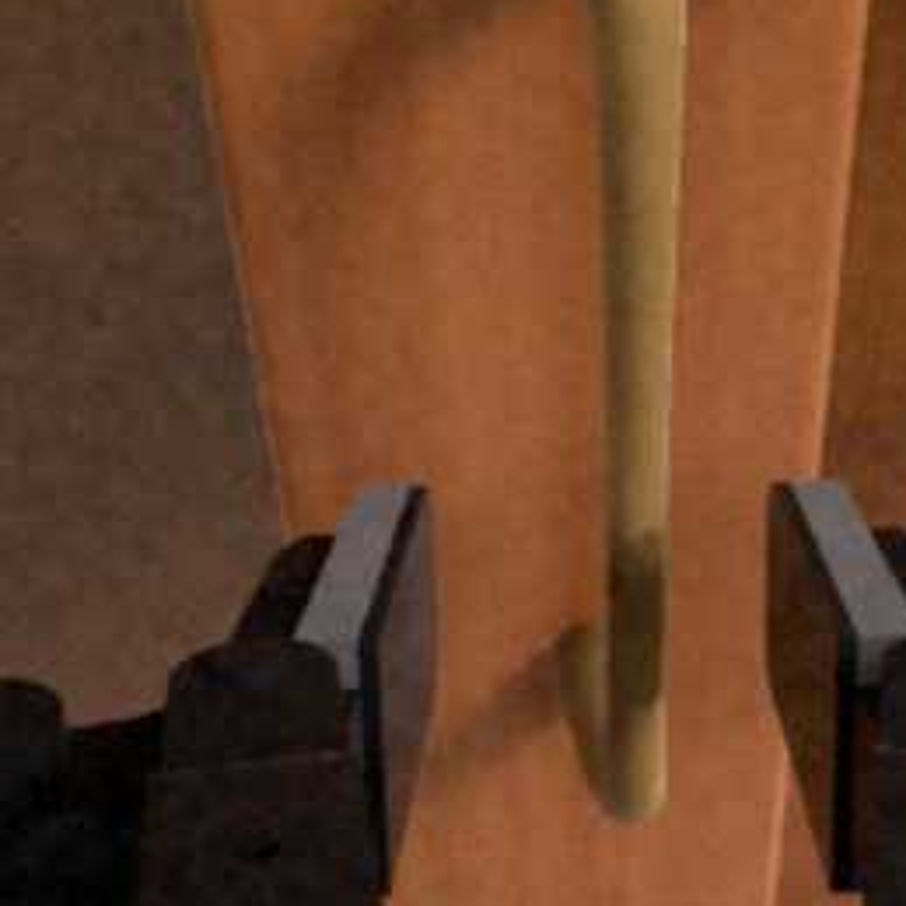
**Question:** To line the hand up with the surface at (620, 834), how far left or right, and how far up or down?
**Answer:** right by 0.2 inches, then down by 2.7 inches

**Question:** Which direction along each gripper axis, and how far, to get the fingertips on the surface at (641, 673)?
**Answer:** right by 0.2 inches, then down by 0.6 inches, then forward by 0.5 inches

**Question:** How far is the surface at (620, 834) in front of your fingers, counting only the direction they point?
**Answer:** about 2.7 inches

